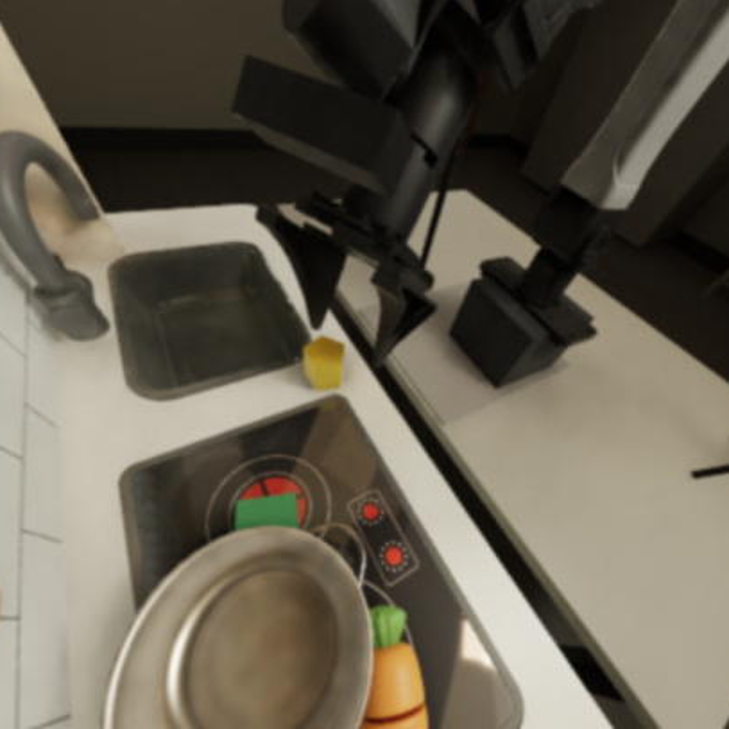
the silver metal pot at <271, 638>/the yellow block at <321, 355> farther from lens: The yellow block
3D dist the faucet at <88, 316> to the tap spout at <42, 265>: 4.7 cm
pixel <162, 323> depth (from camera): 43.7 cm
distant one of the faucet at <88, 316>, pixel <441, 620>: The faucet at <88, 316>
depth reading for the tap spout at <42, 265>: 28.3 cm
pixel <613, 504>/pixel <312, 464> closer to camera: Pixel <312, 464>
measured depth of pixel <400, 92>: 21.4 cm
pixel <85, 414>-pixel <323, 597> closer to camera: Pixel <323, 597>
